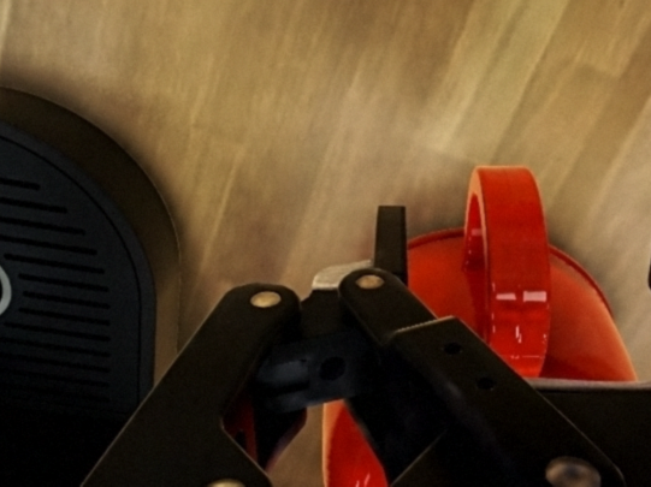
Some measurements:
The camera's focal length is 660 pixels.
the spot at (x=631, y=236) left-right offset relative to the gripper (inches; use signs: + is right) = 2
the spot at (x=584, y=279) lateral side relative to the gripper = right
fingertips → the spot at (x=610, y=81) (inches) = 3
the spot at (x=631, y=236) vertical alignment error from the gripper's centerline, hand camera (inches; use signs: + is up) = -1
axial distance tip to the spot at (x=584, y=279) (inches) = 2
